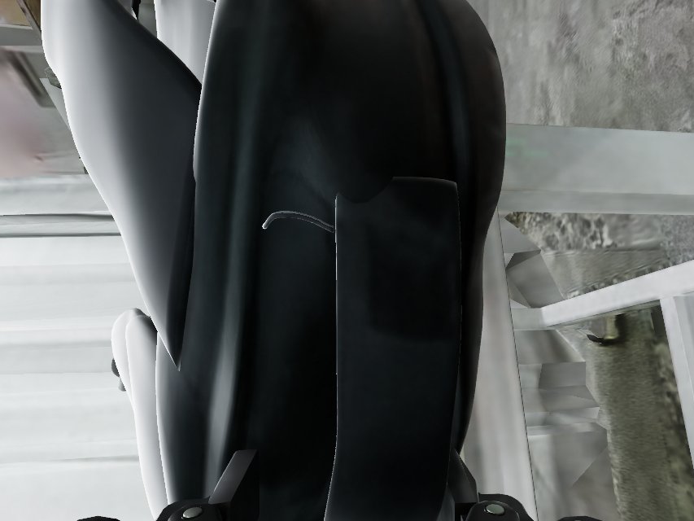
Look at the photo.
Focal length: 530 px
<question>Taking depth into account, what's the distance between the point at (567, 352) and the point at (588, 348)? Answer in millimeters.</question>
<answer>About 72 millimeters</answer>
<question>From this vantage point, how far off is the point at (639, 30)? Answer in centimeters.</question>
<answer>About 119.9 centimeters</answer>
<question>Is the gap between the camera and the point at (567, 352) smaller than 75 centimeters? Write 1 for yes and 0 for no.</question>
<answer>0</answer>
